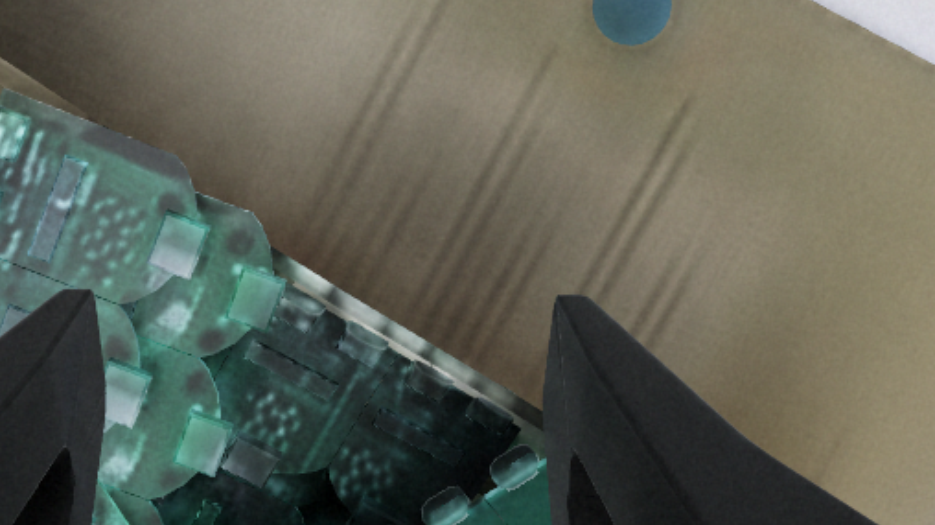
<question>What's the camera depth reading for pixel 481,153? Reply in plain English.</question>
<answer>Seen from the camera, pixel 481,153 lies at a depth of 287 mm.</answer>
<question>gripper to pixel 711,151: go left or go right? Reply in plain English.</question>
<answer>The lateral correction needed for pixel 711,151 is to the right.</answer>
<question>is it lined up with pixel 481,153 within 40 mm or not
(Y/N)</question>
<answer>N</answer>
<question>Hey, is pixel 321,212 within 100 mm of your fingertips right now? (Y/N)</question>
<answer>N</answer>
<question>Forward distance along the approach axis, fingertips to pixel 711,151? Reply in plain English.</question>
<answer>Measured along the approach axis, the fingertips are short of pixel 711,151 by 150 mm.</answer>
